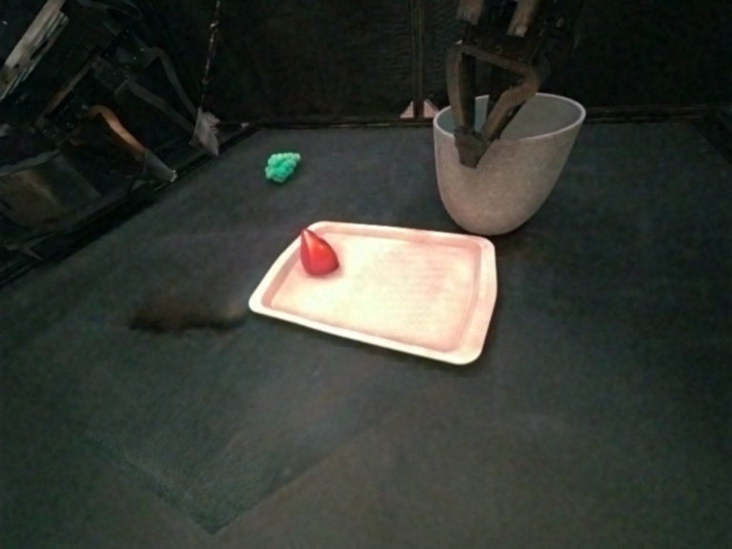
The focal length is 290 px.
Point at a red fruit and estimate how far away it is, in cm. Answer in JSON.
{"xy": [317, 251], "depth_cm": 28.7}
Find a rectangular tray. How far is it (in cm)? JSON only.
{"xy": [406, 293], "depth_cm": 27.1}
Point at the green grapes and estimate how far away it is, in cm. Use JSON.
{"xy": [281, 172], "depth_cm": 46.7}
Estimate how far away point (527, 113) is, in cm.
29.8
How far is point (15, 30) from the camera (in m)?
0.182
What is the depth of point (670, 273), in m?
0.244
